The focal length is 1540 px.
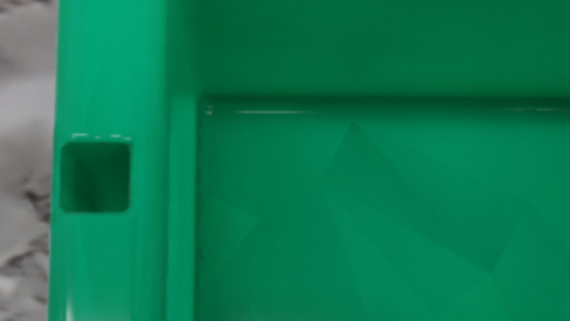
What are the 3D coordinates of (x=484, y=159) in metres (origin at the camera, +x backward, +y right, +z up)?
(-0.222, 0.029, 0.000)

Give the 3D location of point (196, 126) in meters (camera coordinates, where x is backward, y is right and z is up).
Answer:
(-0.220, -0.013, 0.005)

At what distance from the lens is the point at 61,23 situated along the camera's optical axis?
0.466ft

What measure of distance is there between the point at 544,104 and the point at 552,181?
0.011 m

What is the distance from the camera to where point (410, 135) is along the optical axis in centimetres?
22.2

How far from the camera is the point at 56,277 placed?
0.452 feet

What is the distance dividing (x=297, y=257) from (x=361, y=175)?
0.049ft

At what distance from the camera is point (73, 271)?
137 millimetres

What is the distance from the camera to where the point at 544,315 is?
0.218 metres

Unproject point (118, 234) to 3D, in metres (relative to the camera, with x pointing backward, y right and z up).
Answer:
(-0.138, -0.015, -0.007)

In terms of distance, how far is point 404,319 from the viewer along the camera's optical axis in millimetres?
217

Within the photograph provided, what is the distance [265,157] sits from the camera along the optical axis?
221mm

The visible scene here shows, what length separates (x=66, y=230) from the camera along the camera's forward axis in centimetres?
13.8

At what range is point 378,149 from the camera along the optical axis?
222mm
